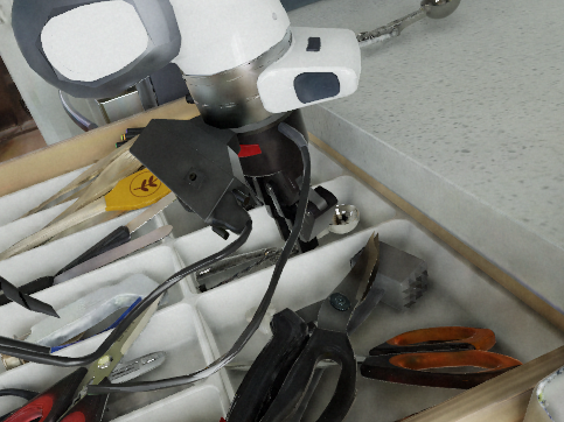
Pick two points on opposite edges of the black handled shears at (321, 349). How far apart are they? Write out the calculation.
Actual size ~ 7.0 cm
Endpoints: (269, 323), (357, 367)
Size in the image = sqrt((357 - 269)**2 + (367 - 323)**2) = 98 px
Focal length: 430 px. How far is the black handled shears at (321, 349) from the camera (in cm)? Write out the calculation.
Depth = focal length * actual size / size in the image = 430 * 7.0 / 98 = 30.7 cm
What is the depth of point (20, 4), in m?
0.266
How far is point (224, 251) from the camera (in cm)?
25.5
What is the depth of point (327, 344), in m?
0.319
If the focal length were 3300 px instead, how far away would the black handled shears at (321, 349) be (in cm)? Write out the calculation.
Depth = focal length * actual size / size in the image = 3300 * 7.0 / 98 = 235.7 cm
